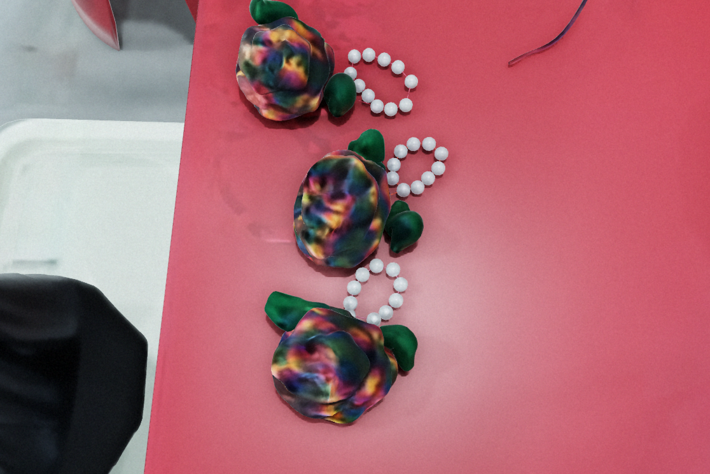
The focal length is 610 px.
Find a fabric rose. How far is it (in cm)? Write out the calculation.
Pixel: (333, 220)
Endpoints: (359, 263), (378, 130)
Apparent size = √((378 - 359)² + (263 - 130)²) = 134 px
Actual size ≈ 6.5 cm
Depth = focal length × actual size / apparent size = 610 × 6.5 / 134 = 29.6 cm
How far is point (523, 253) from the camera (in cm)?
29.6
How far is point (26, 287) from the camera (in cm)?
53.5
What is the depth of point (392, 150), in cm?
31.0
